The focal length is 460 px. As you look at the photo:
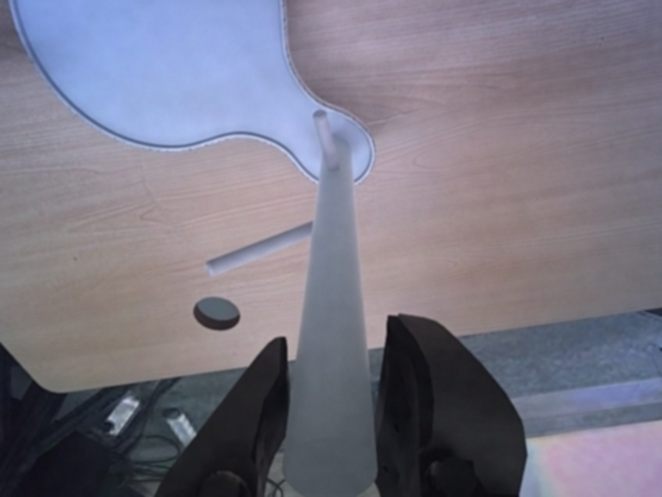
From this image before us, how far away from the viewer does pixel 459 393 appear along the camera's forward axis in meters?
0.083

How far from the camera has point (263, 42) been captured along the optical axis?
289 mm

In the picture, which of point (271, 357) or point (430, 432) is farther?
point (271, 357)

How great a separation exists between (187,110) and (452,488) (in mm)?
295

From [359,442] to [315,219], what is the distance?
0.122m

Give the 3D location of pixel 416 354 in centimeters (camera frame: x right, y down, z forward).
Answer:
(1.7, 2.1, 9.0)

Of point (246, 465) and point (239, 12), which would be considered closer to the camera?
point (246, 465)

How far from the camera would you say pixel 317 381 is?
10.8 cm

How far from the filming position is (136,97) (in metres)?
0.306

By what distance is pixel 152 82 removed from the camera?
0.301 m

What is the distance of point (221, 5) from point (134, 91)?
82mm

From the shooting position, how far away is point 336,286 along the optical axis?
14.5 cm

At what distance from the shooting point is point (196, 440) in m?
0.096

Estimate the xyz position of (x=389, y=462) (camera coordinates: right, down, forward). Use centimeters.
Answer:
(1.5, 5.5, 11.7)

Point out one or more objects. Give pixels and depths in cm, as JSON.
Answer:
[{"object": "white stand", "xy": [178, 87], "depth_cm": 30.3}]

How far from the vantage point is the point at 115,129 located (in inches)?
12.46

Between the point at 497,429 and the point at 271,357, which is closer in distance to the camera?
the point at 497,429

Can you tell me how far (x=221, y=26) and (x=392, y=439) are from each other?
0.878 feet
